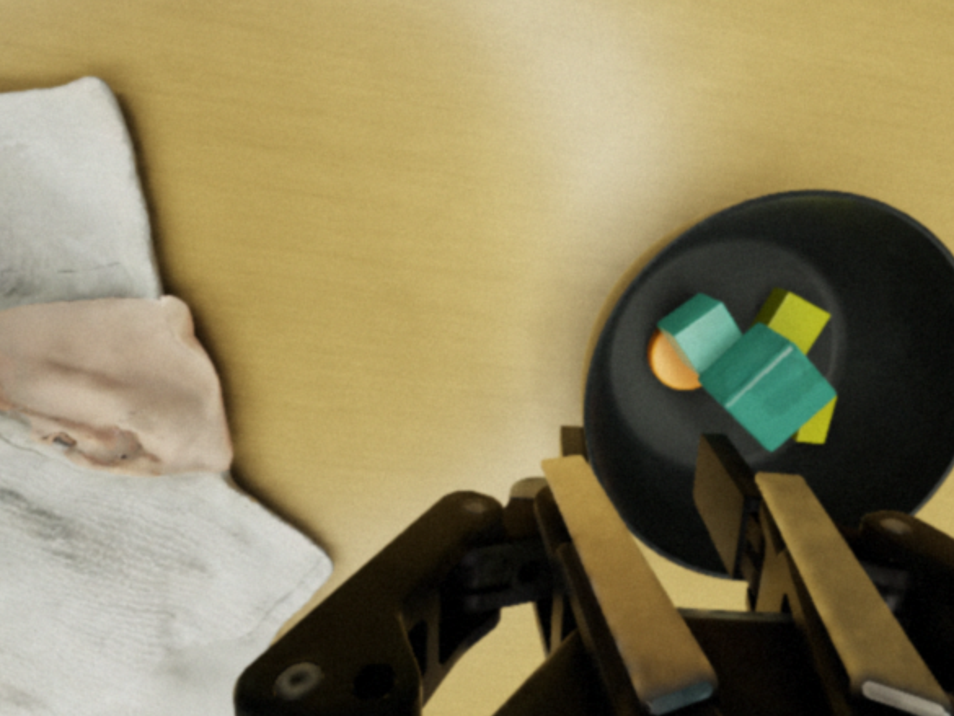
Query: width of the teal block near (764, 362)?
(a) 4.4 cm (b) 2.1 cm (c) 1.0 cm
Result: (a)
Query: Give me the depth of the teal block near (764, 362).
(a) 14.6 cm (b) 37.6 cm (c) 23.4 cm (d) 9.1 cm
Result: (c)
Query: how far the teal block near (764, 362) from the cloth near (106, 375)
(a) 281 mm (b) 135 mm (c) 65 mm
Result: (a)
